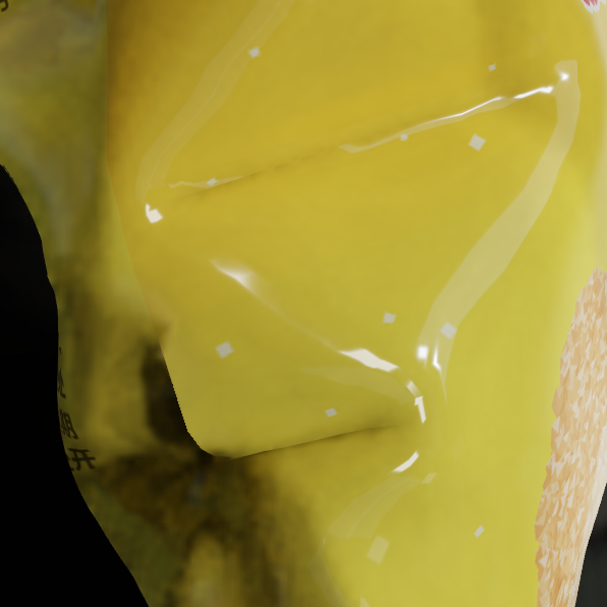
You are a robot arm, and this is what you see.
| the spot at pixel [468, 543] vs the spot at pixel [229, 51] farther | The spot at pixel [468, 543] |
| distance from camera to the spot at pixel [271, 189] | 11 cm |
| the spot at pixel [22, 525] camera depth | 19 cm |
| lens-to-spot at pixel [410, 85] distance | 11 cm |
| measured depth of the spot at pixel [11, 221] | 22 cm |
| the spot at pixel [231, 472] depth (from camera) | 12 cm |
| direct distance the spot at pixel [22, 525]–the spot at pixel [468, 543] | 10 cm |
